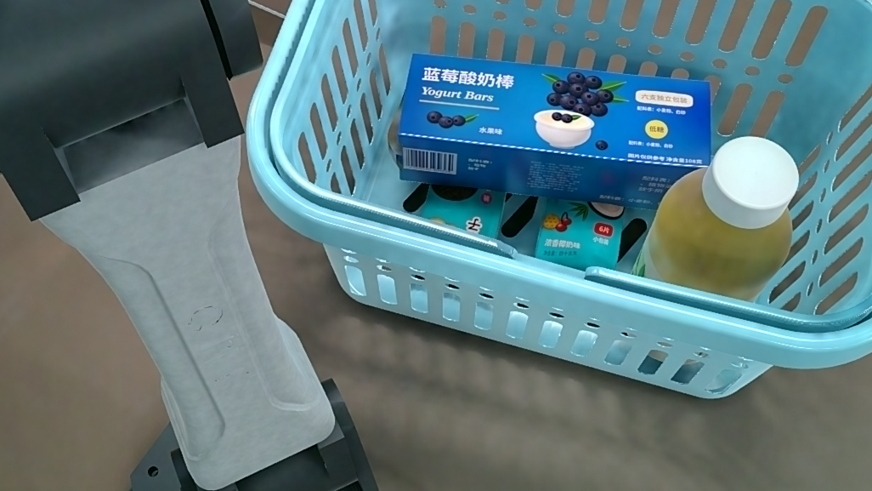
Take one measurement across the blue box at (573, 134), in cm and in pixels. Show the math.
True span ≈ 18.0 cm
Opposite edges: (394, 117), (711, 148)
Span in pixels = sqrt((711 - 394)^2 + (148 - 117)^2) = 319 px
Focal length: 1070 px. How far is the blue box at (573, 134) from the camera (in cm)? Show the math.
Depth = focal length * true span / span in pixels = 1070 * 18.0 / 319 = 60.4 cm
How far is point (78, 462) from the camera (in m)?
0.628
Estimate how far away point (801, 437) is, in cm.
61.5
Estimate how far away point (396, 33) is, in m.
0.683
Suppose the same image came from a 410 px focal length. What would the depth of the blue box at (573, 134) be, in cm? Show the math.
Depth = focal length * true span / span in pixels = 410 * 18.0 / 319 = 23.1 cm
